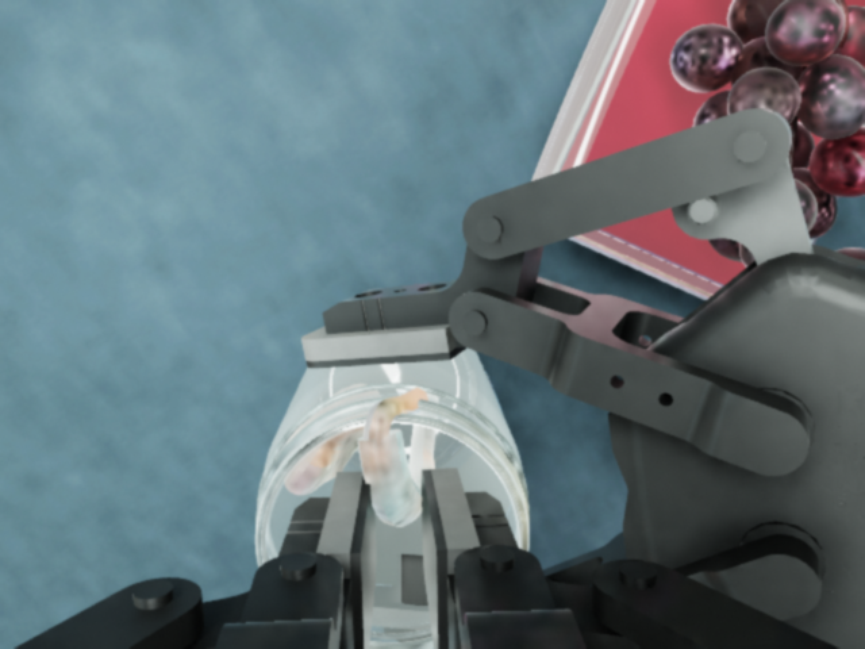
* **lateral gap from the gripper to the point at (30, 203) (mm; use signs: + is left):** 111
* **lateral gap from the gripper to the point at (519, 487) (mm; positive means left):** -24
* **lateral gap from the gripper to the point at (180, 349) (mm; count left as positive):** 68
